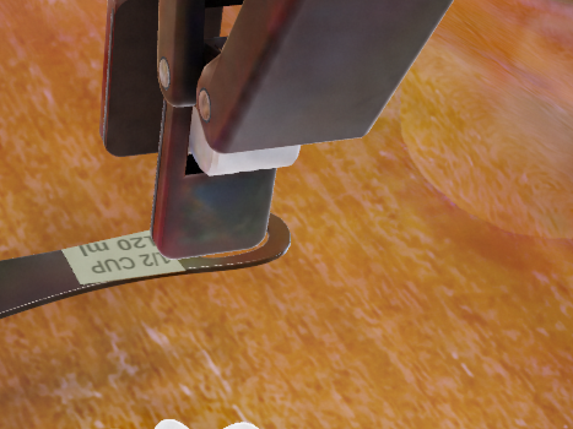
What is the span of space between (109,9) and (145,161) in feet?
0.660

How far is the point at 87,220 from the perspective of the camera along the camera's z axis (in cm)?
49.6

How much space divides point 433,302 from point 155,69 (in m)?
0.192

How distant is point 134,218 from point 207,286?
0.033 m

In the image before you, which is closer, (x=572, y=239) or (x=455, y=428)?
(x=455, y=428)

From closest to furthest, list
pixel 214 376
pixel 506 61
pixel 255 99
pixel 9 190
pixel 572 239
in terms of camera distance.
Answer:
pixel 255 99 < pixel 214 376 < pixel 9 190 < pixel 572 239 < pixel 506 61

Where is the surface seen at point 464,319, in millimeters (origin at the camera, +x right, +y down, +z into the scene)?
(53, 31, 497)

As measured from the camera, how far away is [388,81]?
0.260m

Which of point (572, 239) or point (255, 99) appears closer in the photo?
point (255, 99)

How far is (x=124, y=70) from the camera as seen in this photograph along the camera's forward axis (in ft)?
1.074

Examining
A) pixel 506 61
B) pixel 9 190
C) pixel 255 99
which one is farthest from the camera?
pixel 506 61

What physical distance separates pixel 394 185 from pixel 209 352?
100 mm

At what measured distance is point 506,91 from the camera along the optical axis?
0.585m

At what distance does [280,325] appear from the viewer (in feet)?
1.575

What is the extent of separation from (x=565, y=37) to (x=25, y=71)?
20.2 centimetres

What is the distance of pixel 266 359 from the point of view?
469mm

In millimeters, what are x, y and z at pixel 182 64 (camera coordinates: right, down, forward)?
(-17, -25, 279)

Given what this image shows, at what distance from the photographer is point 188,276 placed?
48.7 centimetres

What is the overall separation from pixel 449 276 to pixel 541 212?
0.049 metres

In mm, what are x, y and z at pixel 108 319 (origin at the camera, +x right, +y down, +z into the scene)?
(-50, 29, 469)

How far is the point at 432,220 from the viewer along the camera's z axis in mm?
527

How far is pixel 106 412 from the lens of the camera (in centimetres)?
44.4

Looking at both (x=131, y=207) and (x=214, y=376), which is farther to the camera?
(x=131, y=207)
